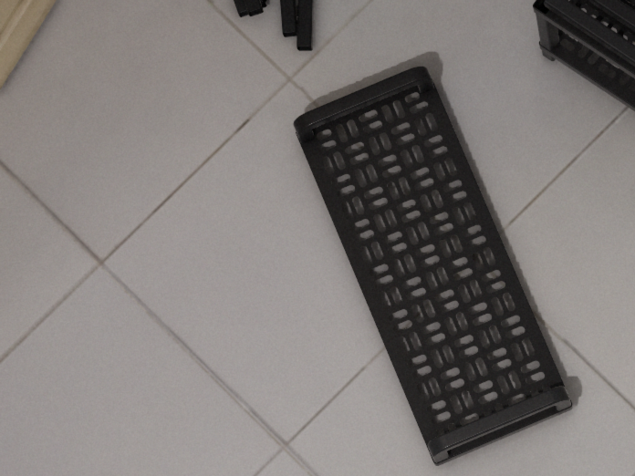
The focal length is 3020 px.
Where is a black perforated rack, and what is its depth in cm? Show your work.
Location: (466, 439)
Edge pixels: (358, 90), (504, 437)
Apparent span = √((504 - 358)² + (437 - 90)²) = 376 px
Actual span ≈ 56.2 cm
Distance from the camera = focal length · actual span / apparent span = 3020 · 56.2 / 376 = 451.4 cm
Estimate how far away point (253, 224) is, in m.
4.529
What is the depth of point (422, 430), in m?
4.406
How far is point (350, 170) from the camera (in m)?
4.497
